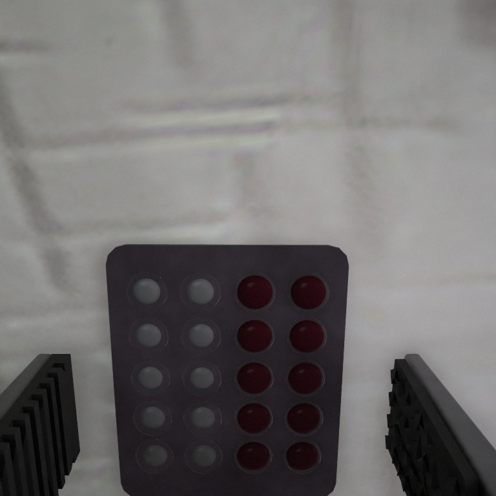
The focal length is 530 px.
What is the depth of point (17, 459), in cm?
8.7
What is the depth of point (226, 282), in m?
0.11
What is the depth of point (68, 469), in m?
0.11
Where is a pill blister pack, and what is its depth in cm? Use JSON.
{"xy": [213, 354], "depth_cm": 11.8}
